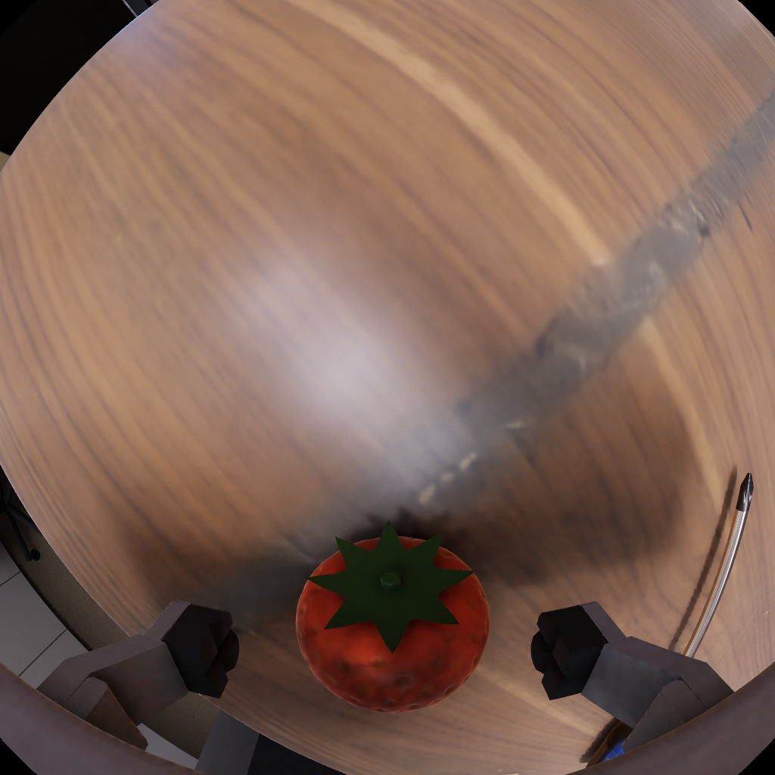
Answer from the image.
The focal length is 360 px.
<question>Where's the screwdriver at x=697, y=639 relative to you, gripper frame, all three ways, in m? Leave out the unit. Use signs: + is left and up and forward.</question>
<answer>-0.131, -0.047, 0.008</answer>
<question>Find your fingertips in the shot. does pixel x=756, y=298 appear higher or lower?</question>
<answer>higher</answer>
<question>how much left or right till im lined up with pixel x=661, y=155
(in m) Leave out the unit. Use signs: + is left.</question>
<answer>-0.092</answer>
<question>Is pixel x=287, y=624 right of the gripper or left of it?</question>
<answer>left</answer>
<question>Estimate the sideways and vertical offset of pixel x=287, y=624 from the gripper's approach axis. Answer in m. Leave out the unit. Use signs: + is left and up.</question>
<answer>0.031, -0.017</answer>
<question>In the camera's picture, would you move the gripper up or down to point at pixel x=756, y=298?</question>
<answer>up</answer>
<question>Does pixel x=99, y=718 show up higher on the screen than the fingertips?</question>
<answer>no</answer>
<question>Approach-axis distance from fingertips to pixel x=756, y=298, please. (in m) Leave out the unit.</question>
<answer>0.020</answer>
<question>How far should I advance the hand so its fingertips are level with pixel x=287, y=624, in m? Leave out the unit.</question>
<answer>0.021</answer>
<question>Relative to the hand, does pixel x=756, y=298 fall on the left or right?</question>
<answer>right</answer>
